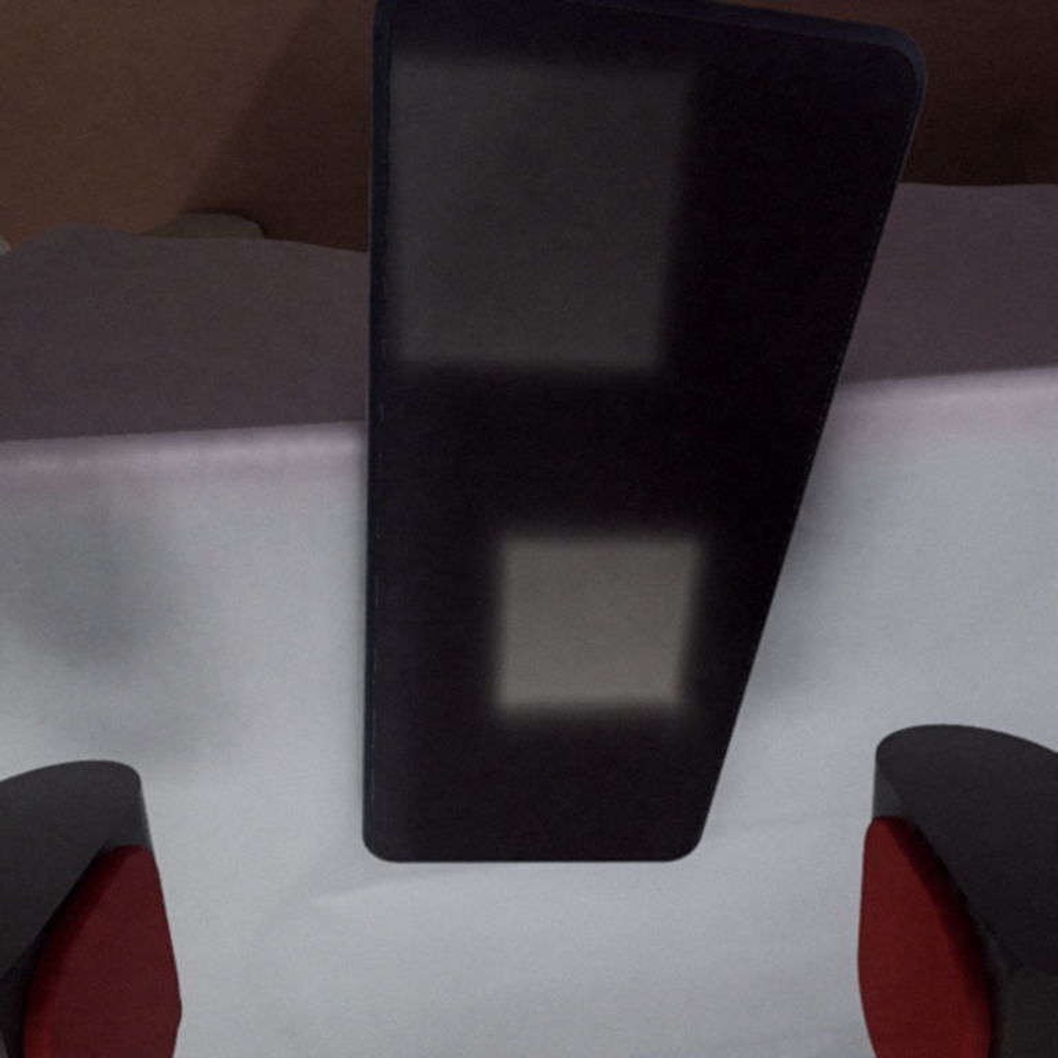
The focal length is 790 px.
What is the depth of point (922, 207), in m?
0.271
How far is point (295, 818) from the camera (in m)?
0.170
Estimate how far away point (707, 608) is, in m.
0.140
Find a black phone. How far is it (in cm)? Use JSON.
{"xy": [711, 170], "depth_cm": 10.6}
